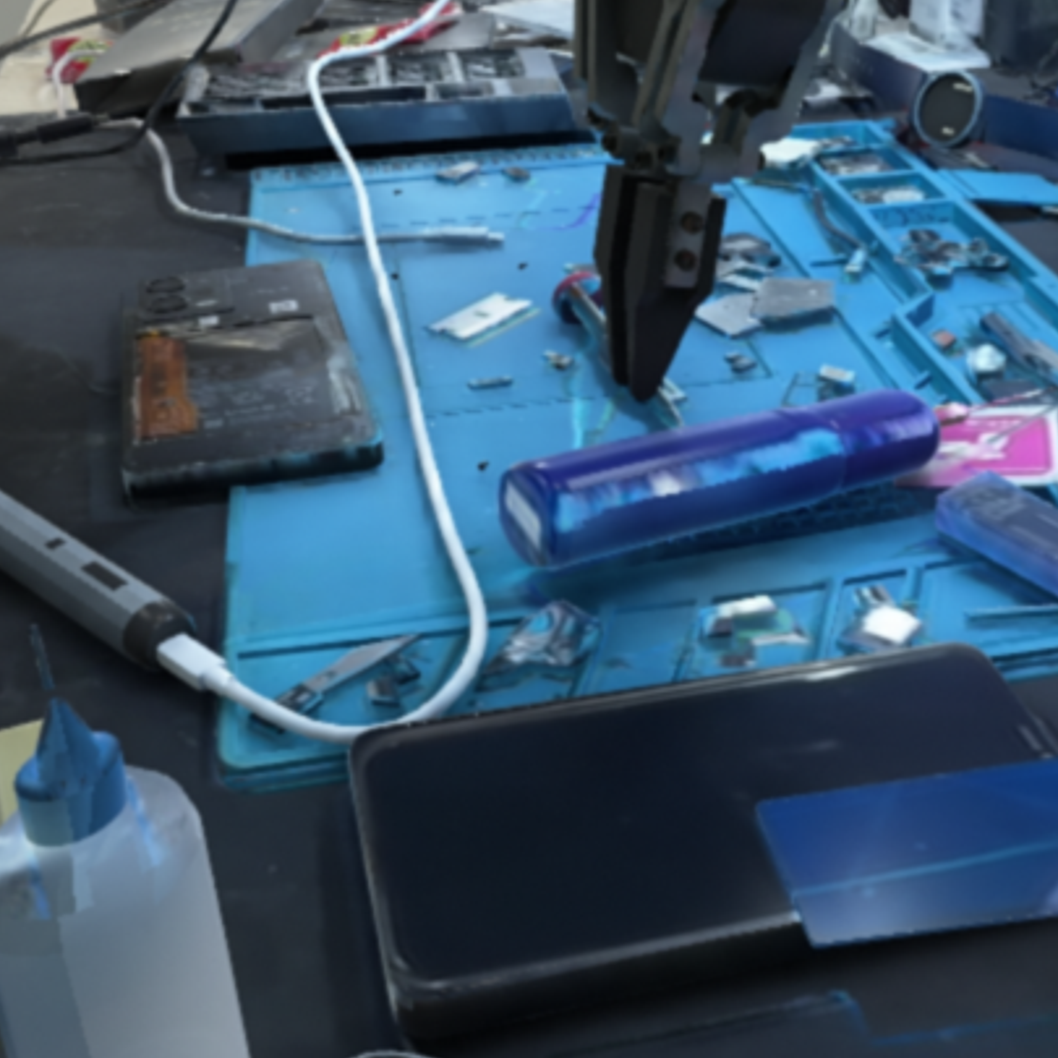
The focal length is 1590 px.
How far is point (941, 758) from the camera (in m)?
0.346
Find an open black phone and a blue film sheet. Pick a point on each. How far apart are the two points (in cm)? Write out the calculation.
Open black phone: at (199, 414), depth ≈ 50.5 cm
Blue film sheet: at (913, 876), depth ≈ 31.0 cm
Offset across the image ≈ 21.8 cm
Depth offset = 50.5 - 31.0 = 19.5 cm
Straight-line distance = sqrt(offset across the image^2 + depth offset^2) = sqrt(21.8^2 + 19.5^2) = 29.2 cm
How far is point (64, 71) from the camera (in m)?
0.913
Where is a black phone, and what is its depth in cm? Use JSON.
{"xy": [636, 800], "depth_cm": 33.5}
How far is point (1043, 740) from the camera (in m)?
0.351
